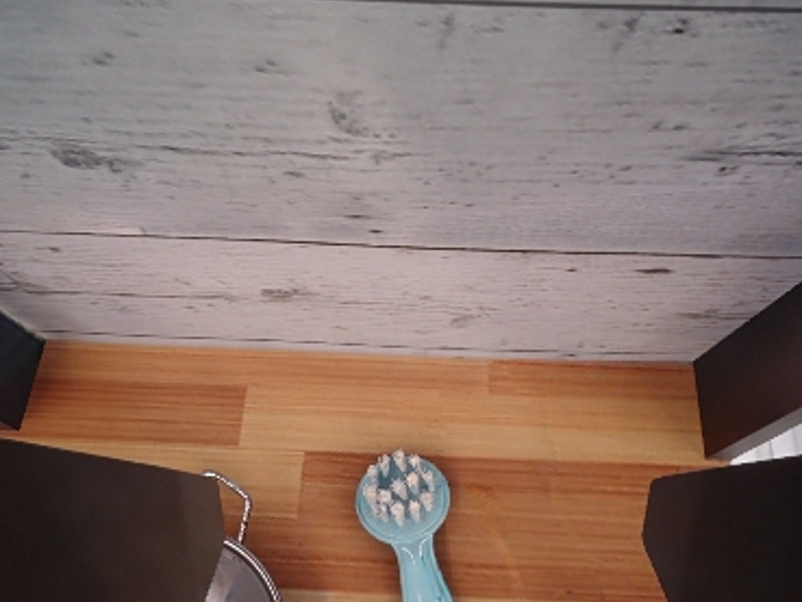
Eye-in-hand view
[request] Move the jaws to point at the scrub brush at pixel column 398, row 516: how far each way, in inches?
[reply] 0.3 in to the left, 4.9 in down.
[request] how much to nudge the hand left or right for the spot at pixel column 594, row 503
In inches, please.
[reply] 3.2 in to the right.
[request] Are the gripper fingertips closer than 3.9 in to the spot at pixel column 646, row 561?
[reply] No.
[request] From fingertips to the spot at pixel column 514, row 422, what's the distance, in inches?
[reply] Around 9.0 in.
[request] Give the along-axis distance from the fingertip plane to the scrub brush. In inches, please.
[reply] Around 5.4 in.
